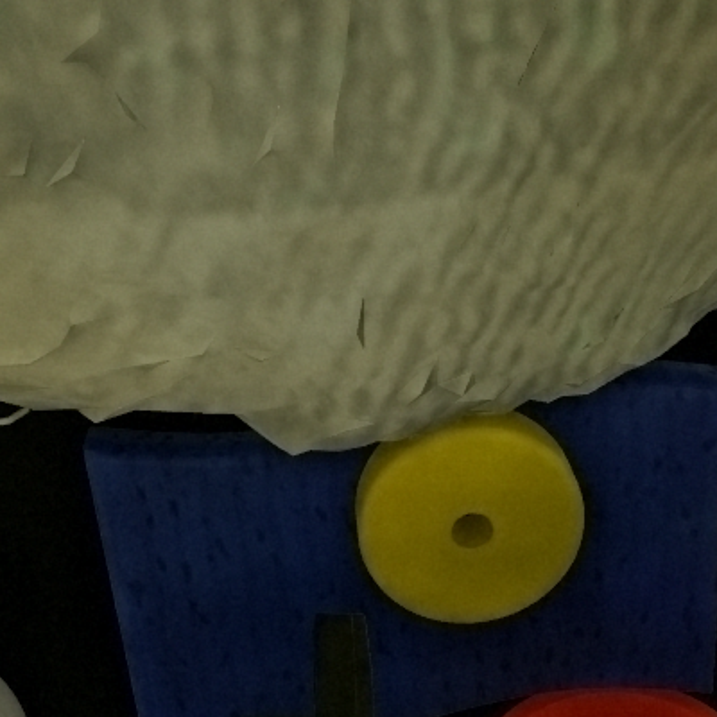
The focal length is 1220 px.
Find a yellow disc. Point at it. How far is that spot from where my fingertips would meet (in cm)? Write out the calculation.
Where the fingertips would meet: at (539, 667), depth: about 17.0 cm
Yellow disc: at (409, 565), depth: about 19.7 cm
Forward = object depth - fingertip depth = 19.7 - 17.0 = 2.7 cm
Right of the fingertips: about -1.6 cm
Down from the fingertips: about -1.2 cm
Straight-line distance = sqrt(forward^2 + right^2 + down^2) = sqrt(2.7^2 + (-1.6)^2 + (-1.2)^2) = 3.4 cm
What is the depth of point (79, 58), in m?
0.14
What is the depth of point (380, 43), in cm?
14.9
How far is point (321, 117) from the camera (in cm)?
15.3
